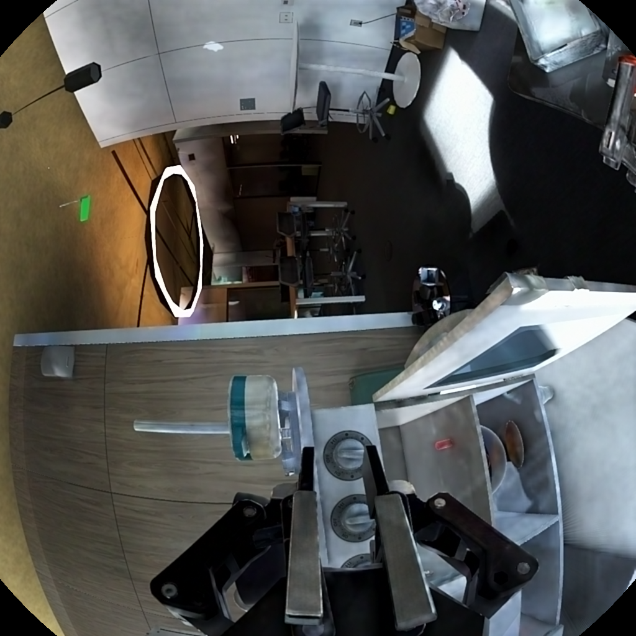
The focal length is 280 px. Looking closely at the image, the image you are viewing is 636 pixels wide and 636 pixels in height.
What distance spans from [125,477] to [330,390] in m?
1.452

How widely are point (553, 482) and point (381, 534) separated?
1.459 ft

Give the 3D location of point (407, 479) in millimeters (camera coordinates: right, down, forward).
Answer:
(196, 354, 532)

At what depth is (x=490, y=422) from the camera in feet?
1.520

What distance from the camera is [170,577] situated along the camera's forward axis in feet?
0.184

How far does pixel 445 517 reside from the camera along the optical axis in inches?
3.33

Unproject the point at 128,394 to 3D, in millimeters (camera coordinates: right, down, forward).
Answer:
(-1206, 484, 1479)

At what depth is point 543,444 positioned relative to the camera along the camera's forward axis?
32.2 centimetres

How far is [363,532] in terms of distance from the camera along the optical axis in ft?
0.806

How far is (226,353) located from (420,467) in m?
1.391

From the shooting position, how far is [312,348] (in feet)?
5.629

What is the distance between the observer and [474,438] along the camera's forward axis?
32.6 cm

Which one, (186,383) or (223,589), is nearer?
(223,589)

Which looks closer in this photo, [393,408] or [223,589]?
[223,589]

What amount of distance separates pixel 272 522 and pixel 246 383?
27.2 cm

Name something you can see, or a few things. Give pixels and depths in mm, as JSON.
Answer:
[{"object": "white pot", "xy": [253, 422], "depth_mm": 321}]

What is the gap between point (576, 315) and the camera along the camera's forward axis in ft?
0.510

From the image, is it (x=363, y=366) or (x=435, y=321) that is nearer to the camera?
(x=435, y=321)
